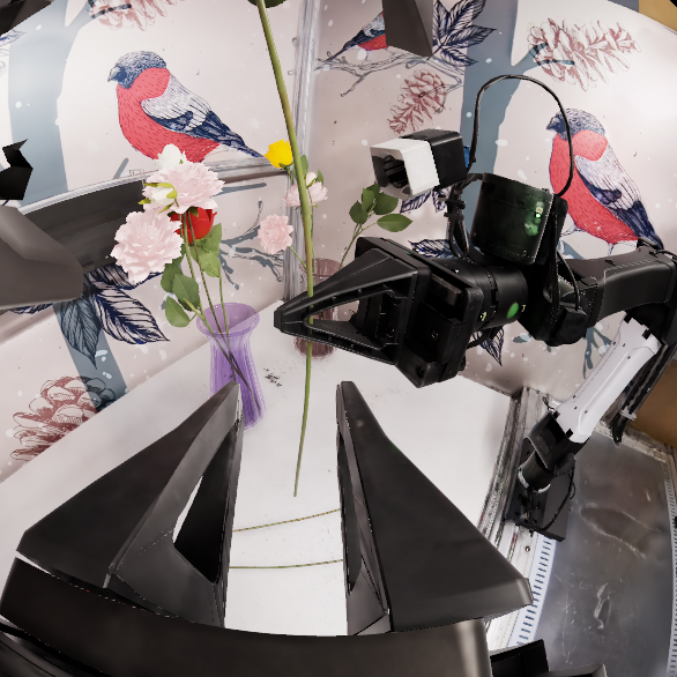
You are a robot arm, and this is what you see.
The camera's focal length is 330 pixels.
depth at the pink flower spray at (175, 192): 25.1 centimeters.
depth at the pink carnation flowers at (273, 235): 59.5 centimeters.
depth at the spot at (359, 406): 8.5 centimeters.
